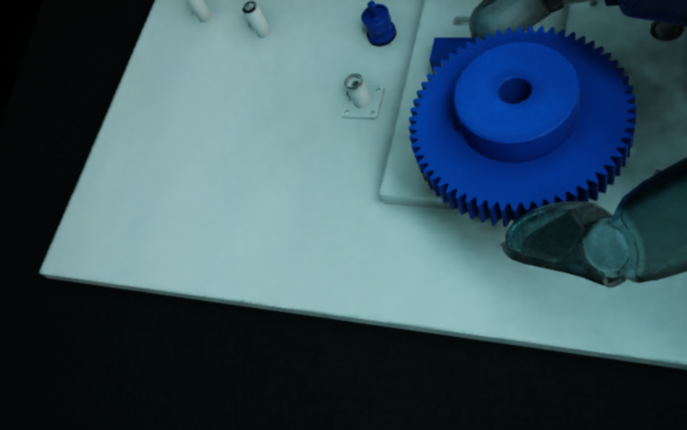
| the blue short cylinder at (371, 18) camera distance (mm) | 332 |
| camera range to the surface at (639, 275) (mm) | 160 |
| proximity winner the surface at (679, 165) vs the surface at (654, 74) | surface at (679, 165) |
| depth of the surface at (67, 130) (mm) | 386 |
